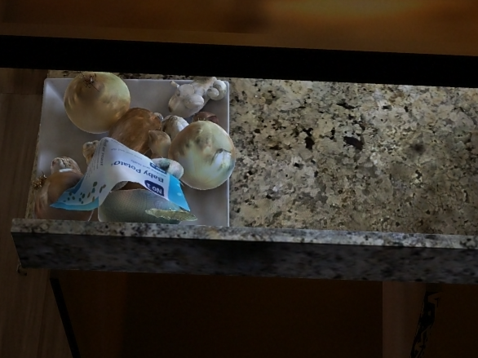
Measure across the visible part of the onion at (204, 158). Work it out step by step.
Actual span: about 9.3 cm
Opposite edges: (185, 126), (221, 184)
Apparent span = sqrt((221 - 185)^2 + (184 - 126)^2) = 68 px
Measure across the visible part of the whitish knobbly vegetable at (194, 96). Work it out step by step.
Actual span: about 8.2 cm
Opposite edges: (169, 100), (225, 93)
Apparent span = sqrt((225 - 169)^2 + (100 - 93)^2) = 56 px
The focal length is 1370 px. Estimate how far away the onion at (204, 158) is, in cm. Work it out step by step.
Distance = focal length * actual span / apparent span = 1370 * 9.3 / 68 = 187.4 cm
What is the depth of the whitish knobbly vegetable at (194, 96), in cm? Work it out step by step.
Distance = focal length * actual span / apparent span = 1370 * 8.2 / 56 = 200.6 cm
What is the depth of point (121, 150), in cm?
181.6
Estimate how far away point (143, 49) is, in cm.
143.8
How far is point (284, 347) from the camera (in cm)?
271.1
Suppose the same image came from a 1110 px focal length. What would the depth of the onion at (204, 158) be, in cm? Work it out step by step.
Distance = focal length * actual span / apparent span = 1110 * 9.3 / 68 = 151.8 cm
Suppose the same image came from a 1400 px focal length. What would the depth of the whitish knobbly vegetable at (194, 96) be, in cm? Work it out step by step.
Distance = focal length * actual span / apparent span = 1400 * 8.2 / 56 = 205.0 cm
